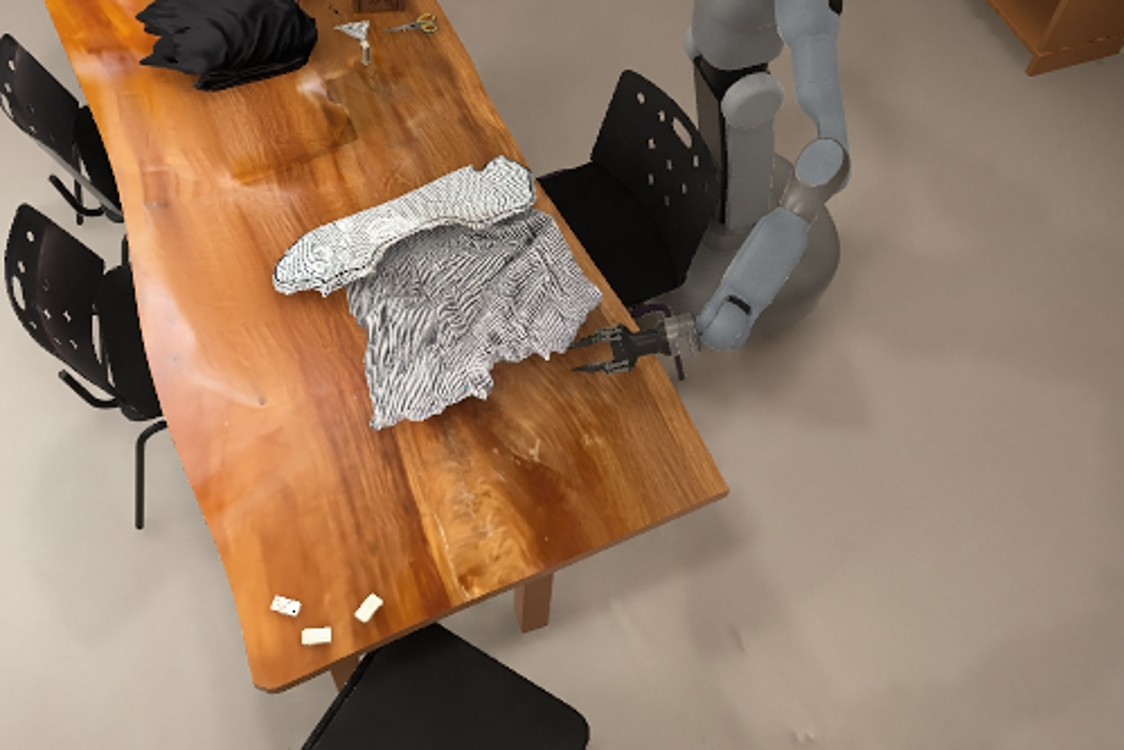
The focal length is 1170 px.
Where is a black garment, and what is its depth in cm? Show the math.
Pixel: (257, 48)
Endpoints: (153, 51), (315, 22)
Size in the image = sqrt((315 - 153)^2 + (51 - 22)^2) = 165 px
True size: about 39.1 cm
Distance from the camera = focal length * true size / size in the image = 1170 * 39.1 / 165 = 277.3 cm
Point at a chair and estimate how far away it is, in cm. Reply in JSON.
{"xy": [604, 194], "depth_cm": 302.5}
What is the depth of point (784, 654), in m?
2.799
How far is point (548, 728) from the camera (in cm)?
228.8
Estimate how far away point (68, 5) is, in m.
3.019
